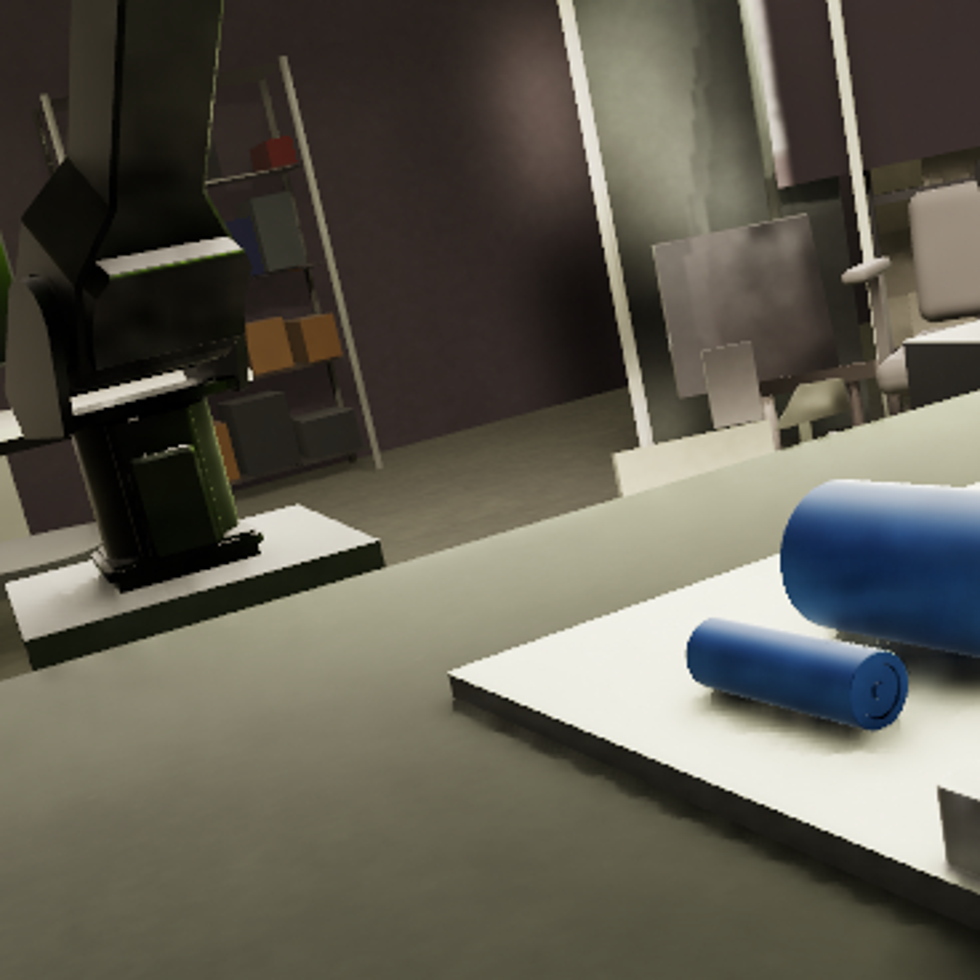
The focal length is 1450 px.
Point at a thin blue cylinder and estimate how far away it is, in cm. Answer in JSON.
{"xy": [845, 672], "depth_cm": 26.2}
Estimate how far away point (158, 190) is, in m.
0.52
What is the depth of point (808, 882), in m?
0.23
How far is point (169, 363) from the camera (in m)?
0.57
